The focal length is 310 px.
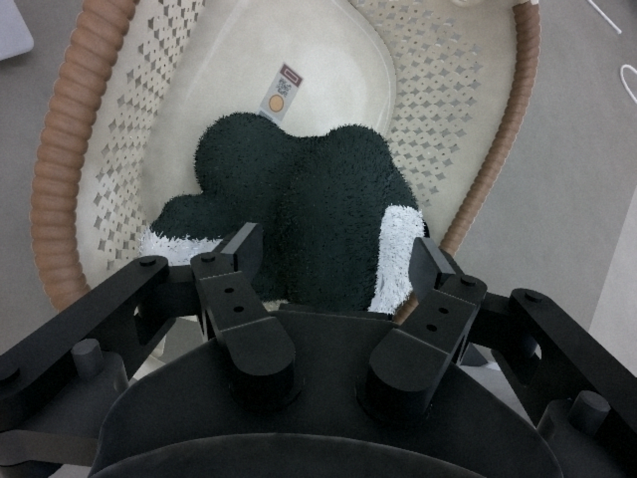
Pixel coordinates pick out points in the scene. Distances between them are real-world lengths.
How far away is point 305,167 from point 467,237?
325mm

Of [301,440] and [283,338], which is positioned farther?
[283,338]

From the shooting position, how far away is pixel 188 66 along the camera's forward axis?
8.19 inches

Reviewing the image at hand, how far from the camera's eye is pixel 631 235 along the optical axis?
1.939ft

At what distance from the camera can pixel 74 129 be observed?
0.355ft

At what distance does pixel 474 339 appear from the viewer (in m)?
0.103

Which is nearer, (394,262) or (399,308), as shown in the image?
(394,262)

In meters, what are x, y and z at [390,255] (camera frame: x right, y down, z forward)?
(0.045, 0.010, 0.191)

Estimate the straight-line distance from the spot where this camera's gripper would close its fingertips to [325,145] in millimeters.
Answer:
58

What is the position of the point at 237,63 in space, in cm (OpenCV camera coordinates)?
(-5.9, -12.9, 22.5)

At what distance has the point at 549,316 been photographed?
8.8 centimetres

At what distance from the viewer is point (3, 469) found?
0.198 ft

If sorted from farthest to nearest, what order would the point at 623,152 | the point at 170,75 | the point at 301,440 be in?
the point at 623,152 > the point at 170,75 > the point at 301,440

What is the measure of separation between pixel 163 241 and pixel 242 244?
6.4 centimetres

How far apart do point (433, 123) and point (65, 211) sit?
0.254m

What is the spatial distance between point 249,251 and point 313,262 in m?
0.033

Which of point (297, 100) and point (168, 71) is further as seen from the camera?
point (297, 100)

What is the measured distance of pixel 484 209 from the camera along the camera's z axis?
1.443 feet

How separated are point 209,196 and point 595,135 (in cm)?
80.3

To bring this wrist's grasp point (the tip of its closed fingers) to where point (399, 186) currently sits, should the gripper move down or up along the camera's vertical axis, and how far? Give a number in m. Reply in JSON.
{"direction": "up", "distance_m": 0.038}

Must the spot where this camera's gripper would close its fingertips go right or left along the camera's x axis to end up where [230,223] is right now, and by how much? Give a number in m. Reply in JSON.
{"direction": "left", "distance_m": 0.062}

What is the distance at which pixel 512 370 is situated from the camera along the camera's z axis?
9.4 centimetres

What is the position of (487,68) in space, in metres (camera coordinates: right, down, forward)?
(0.121, -0.123, 0.221)

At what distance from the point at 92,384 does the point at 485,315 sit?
108mm

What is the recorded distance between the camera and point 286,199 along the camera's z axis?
0.156 meters

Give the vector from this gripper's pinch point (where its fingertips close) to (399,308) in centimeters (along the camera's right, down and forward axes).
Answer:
(5.4, 4.9, 8.4)

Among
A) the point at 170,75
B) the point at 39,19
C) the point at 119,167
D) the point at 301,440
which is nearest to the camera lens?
the point at 301,440
